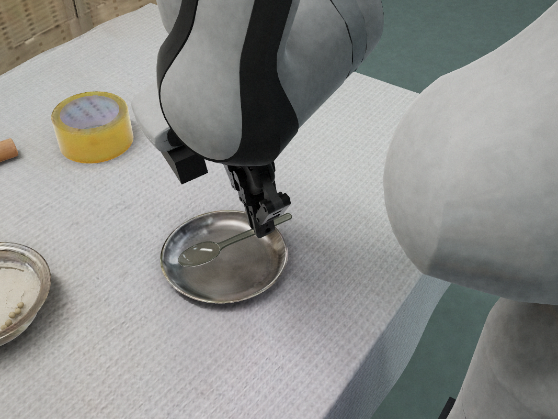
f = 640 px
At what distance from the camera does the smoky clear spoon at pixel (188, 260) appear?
67.9 cm

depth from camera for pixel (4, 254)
67.5 cm

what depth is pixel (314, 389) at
59.5 cm

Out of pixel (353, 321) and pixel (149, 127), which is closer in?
Pixel (149, 127)

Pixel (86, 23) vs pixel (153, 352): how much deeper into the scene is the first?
76.7 cm

